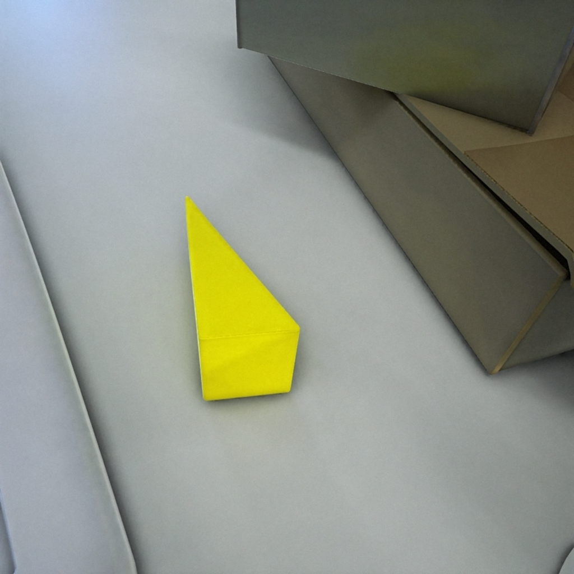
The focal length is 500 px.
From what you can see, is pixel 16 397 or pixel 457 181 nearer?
pixel 16 397

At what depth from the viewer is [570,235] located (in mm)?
124

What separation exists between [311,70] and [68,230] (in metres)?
0.14

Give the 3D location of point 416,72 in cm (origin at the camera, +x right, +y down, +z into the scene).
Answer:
(4.2, -7.0, 16.4)

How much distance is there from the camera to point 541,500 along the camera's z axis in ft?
0.43

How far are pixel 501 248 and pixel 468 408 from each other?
4.8 cm

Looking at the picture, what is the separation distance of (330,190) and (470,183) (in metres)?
0.08

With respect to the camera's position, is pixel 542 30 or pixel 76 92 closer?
pixel 542 30

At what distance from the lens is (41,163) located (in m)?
0.21

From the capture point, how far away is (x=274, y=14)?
0.18 m

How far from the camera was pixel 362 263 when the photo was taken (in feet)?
0.61

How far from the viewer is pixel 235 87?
270 mm

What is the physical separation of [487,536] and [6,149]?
0.743 feet

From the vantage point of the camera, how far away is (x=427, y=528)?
125 mm

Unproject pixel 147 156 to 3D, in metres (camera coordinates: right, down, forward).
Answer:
(-0.061, -0.057, 0.220)

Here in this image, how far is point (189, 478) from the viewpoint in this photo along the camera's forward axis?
0.421 feet
